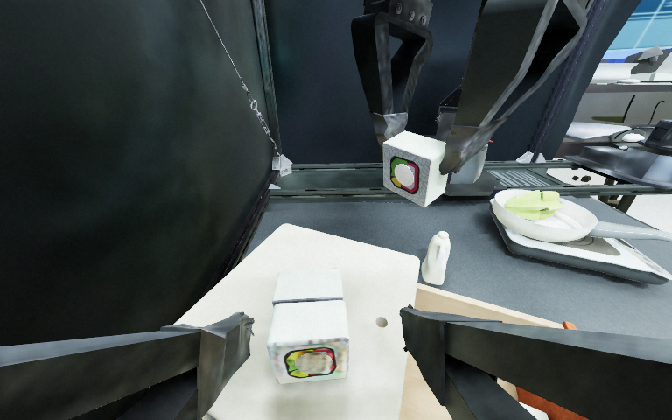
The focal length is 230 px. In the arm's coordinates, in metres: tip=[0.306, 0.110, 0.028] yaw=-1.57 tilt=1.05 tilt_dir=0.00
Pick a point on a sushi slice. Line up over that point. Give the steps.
Sushi slice: at (413, 181)
Spot straight below the gripper: (328, 360)
Gap right in the picture ≈ 0.053 m
Gap up in the picture ≈ 0.079 m
Picture right, in the arm's axes = (cos(yaw), sin(yaw)) = (cos(-1.57), sin(-1.57)) = (0.001, -1.000)
Picture up, in the arm's axes = (-sin(yaw), cos(yaw)) = (1.000, 0.001)
Move = gap right × picture right + gap up × picture up = 0.053 × (0.001, -1.000) + 0.079 × (1.000, 0.001) = (0.079, -0.053) m
New position = tip + move = (0.306, 0.110) + (0.079, -0.053) = (0.385, 0.057) m
Distance to move = √(0.079² + (-0.053)²) = 0.095 m
Lined up already (within 0.02 m)? 0.095 ≥ 0.02, so no
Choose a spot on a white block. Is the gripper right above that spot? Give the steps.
White block: at (294, 342)
Spot straight below the gripper: (328, 360)
Gap right in the picture ≈ -0.015 m
Gap up in the picture ≈ 0.000 m
Picture right, in the arm's axes = (cos(yaw), sin(yaw)) = (cos(-1.57), sin(-1.57)) = (0.001, -1.000)
Picture up, in the arm's axes = (-sin(yaw), cos(yaw)) = (1.000, 0.001)
Move = gap right × picture right + gap up × picture up = -0.015 × (0.001, -1.000) + 0.000 × (1.000, 0.001) = (0.000, 0.015) m
New position = tip + move = (0.306, 0.110) + (0.000, 0.015) = (0.306, 0.125) m
Distance to move = √(0.000² + 0.015²) = 0.015 m
Lined up (within 0.02 m)? 0.015 < 0.02, so yes
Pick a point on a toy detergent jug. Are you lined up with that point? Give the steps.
Toy detergent jug: at (437, 246)
Spot straight below the gripper: (328, 360)
Gap right in the picture ≈ 0.133 m
Gap up in the picture ≈ 0.171 m
Picture right, in the arm's axes = (cos(yaw), sin(yaw)) = (cos(-1.57), sin(-1.57)) = (0.001, -1.000)
Picture up, in the arm's axes = (-sin(yaw), cos(yaw)) = (1.000, 0.001)
Move = gap right × picture right + gap up × picture up = 0.133 × (0.001, -1.000) + 0.171 × (1.000, 0.001) = (0.171, -0.133) m
New position = tip + move = (0.306, 0.110) + (0.171, -0.133) = (0.477, -0.023) m
Distance to move = √(0.171² + (-0.133)²) = 0.217 m
Lined up (within 0.02 m)? 0.217 ≥ 0.02, so no
